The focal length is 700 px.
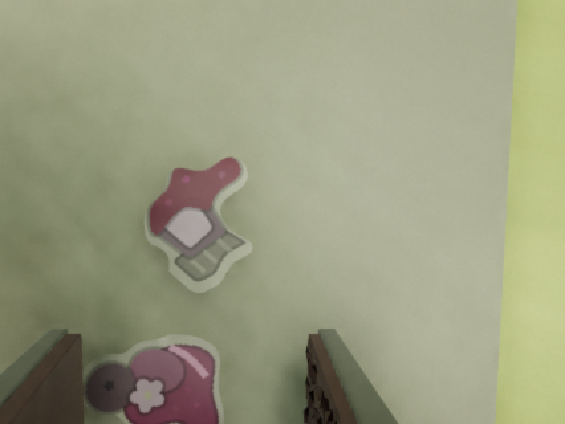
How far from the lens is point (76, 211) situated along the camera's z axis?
0.171 m

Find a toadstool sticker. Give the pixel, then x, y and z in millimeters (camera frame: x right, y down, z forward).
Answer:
(190, 202), at (-23, -2, 172)

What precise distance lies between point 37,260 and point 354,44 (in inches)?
3.89

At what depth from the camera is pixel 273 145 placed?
17.9cm

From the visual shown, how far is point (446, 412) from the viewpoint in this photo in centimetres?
16.6

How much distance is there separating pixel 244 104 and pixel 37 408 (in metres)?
0.099

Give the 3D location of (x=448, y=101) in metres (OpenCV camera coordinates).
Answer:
(0.043, -0.029, 0.185)

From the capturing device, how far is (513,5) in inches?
7.61

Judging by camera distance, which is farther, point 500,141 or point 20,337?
point 500,141

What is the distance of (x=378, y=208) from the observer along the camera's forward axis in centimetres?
17.7

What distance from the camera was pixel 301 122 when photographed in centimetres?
18.1

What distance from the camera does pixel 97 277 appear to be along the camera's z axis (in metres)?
0.167

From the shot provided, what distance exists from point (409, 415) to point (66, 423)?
0.080m

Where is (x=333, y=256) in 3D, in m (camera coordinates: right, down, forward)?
(0.012, 0.011, 0.173)

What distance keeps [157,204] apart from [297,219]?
0.115 feet

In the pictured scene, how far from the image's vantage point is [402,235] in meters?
0.176
